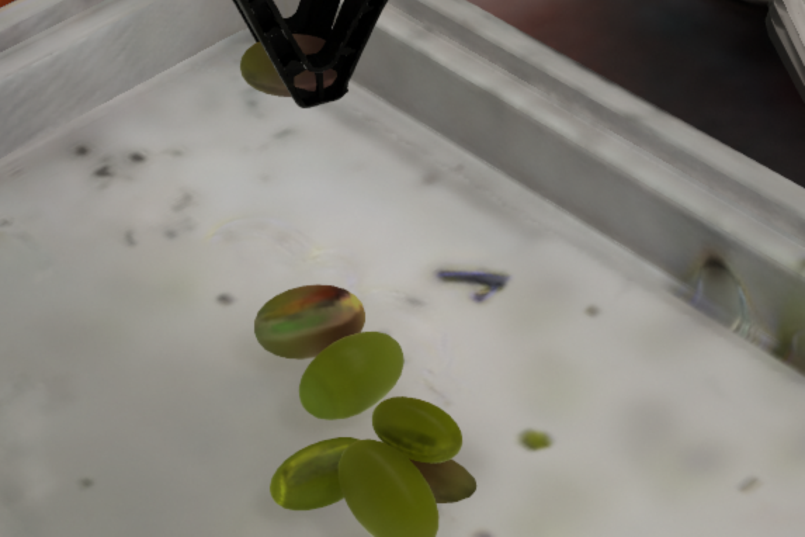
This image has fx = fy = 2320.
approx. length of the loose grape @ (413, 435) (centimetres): 2.5
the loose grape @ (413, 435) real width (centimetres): 1.5
